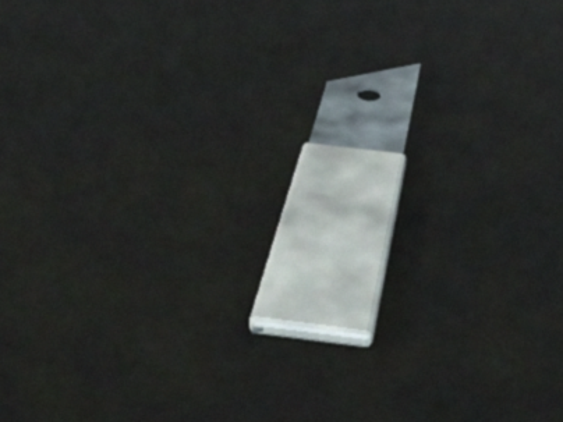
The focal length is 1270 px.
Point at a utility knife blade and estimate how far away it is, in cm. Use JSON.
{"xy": [344, 192], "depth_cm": 22.5}
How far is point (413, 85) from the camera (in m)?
0.257
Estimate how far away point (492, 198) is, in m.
0.231
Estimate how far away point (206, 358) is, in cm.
19.5
